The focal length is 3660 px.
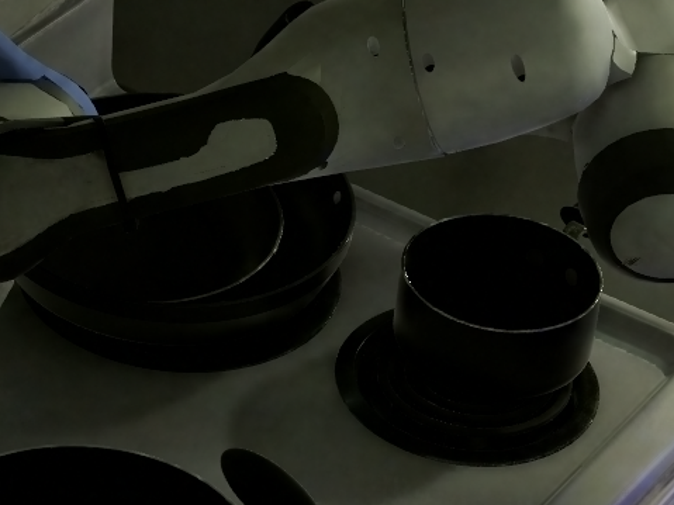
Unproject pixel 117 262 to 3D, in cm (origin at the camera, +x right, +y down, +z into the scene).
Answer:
(-15.9, 0.7, 264.9)

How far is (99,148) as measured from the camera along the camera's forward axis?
2114mm

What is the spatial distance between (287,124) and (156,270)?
21.55 inches

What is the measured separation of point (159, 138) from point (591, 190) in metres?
0.25

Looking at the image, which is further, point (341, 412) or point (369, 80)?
point (341, 412)

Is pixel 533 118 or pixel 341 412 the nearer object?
pixel 533 118

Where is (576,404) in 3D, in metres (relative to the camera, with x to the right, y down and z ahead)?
(0.170, 0.108, 2.608)

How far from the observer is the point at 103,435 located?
2.53 metres

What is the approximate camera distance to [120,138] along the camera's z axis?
6.931ft

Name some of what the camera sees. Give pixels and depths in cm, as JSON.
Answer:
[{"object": "small black pot", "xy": [498, 307], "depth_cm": 266.0}]

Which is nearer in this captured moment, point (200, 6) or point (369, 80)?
point (369, 80)

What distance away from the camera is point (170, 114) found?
211.3 cm

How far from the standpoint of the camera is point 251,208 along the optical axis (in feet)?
8.83

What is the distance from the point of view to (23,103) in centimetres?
217.4

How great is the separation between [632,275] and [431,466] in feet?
1.34

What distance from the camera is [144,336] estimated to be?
8.451ft

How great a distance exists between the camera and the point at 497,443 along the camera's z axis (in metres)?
2.62

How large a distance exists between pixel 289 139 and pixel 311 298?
522mm
